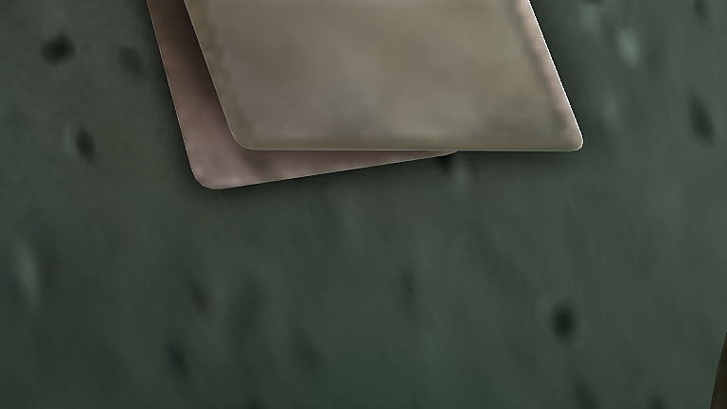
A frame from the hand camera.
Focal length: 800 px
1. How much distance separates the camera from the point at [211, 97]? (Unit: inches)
From where the picture was taken, the point at [211, 97] is about 8.4 in away.
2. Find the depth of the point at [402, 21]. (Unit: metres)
Measured from the camera, the point at [402, 21] is 0.201 m away.
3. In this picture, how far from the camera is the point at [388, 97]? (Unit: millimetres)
The depth of the point at [388, 97] is 203 mm.
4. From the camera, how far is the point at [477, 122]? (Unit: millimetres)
From the lens, the point at [477, 122] is about 206 mm away.
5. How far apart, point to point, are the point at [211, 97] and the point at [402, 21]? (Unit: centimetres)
A string stretched from the point at [211, 97] to the point at [402, 21] would measure 5.5 cm.
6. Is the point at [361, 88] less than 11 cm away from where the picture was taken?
No
